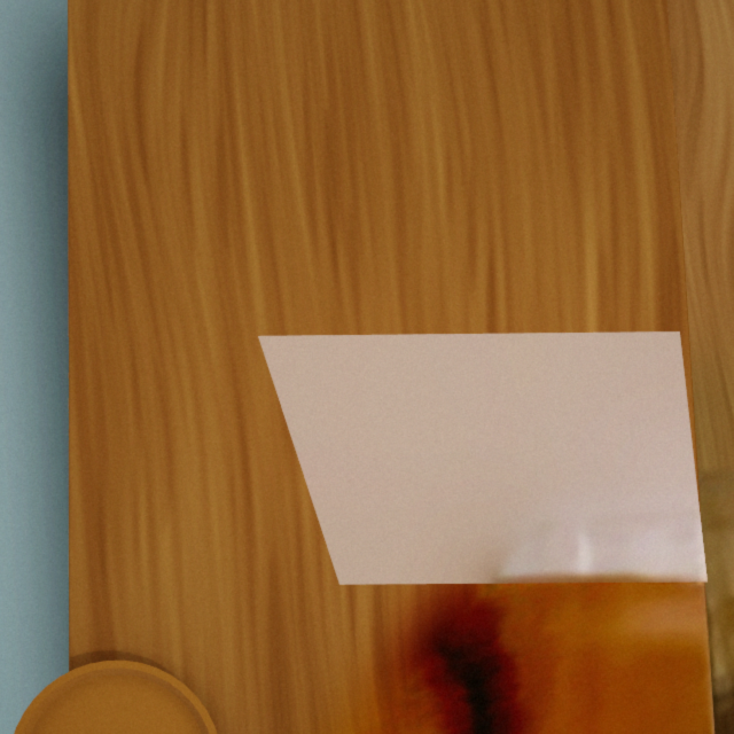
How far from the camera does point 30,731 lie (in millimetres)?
972

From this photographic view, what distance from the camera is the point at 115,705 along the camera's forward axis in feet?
3.210

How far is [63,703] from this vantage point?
97.7cm

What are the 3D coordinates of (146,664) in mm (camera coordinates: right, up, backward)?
(-116, -157, -974)

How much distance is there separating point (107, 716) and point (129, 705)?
0.013 meters

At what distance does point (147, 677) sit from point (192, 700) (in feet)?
0.089

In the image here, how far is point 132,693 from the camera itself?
3.215ft

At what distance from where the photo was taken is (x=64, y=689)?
97.6 centimetres

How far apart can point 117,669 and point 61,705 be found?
36 millimetres

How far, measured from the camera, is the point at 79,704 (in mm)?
977

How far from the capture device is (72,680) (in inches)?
38.30

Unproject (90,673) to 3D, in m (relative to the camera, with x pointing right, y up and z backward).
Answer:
(-0.146, -0.162, -0.974)

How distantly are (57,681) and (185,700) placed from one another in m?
0.067

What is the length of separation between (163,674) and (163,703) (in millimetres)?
17

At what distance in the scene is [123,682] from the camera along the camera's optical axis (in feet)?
3.216

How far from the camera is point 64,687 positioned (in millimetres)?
974

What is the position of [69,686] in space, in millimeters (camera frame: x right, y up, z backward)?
(-157, -169, -976)
